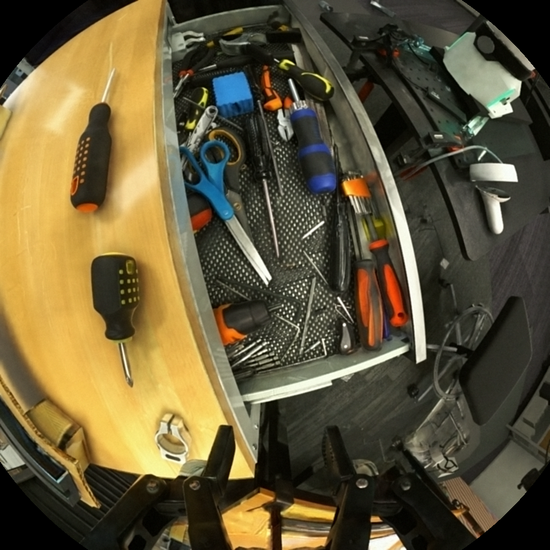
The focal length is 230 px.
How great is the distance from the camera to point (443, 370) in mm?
925

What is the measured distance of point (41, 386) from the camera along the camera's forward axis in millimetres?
151

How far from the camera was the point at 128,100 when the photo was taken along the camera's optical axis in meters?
0.141

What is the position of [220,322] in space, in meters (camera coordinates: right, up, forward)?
(-0.058, -0.050, 0.234)

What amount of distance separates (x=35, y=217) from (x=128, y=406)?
22.0 cm

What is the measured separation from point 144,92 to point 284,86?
21.4 centimetres

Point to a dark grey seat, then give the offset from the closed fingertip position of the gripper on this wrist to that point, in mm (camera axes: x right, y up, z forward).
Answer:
(497, 369), offset (866, -276, 428)

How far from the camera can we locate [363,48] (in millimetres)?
240

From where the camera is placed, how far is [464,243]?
27.7 centimetres

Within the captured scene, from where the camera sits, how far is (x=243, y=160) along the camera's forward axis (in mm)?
254

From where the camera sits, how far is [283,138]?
0.255m

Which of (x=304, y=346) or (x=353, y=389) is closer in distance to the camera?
(x=304, y=346)

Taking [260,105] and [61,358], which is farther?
[260,105]

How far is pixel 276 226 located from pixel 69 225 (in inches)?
8.97

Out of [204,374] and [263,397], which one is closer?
[204,374]

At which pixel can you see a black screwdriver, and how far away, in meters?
[98,147], 0.123 meters

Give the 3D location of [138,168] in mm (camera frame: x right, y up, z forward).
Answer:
(-108, 84, 145)

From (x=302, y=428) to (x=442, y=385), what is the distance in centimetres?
94.0

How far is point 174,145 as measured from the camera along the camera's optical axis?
186mm
